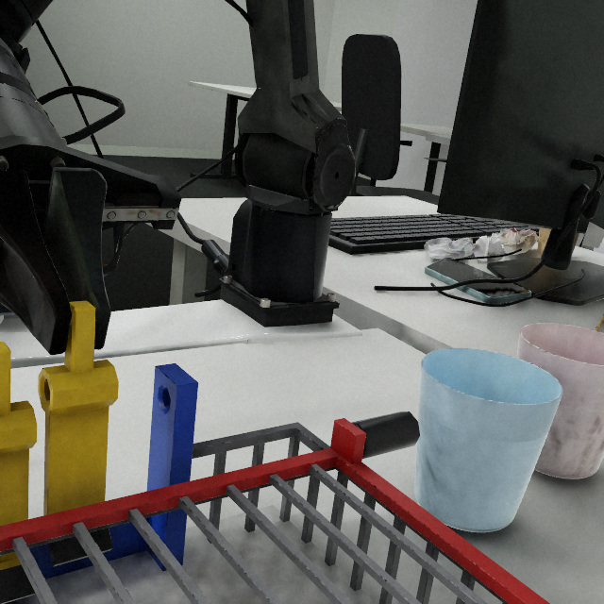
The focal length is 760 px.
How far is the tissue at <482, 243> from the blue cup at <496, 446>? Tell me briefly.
0.703 m or so.

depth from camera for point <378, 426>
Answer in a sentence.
That's 0.342 m.

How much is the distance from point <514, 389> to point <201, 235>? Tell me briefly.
Best guess: 0.679 m.

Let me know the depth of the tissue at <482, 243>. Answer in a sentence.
I'd estimate 1.056 m.

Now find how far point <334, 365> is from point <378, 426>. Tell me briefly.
Roughly 0.282 m in a straight line.

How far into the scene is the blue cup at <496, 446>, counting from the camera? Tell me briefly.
Estimated at 0.387 m.

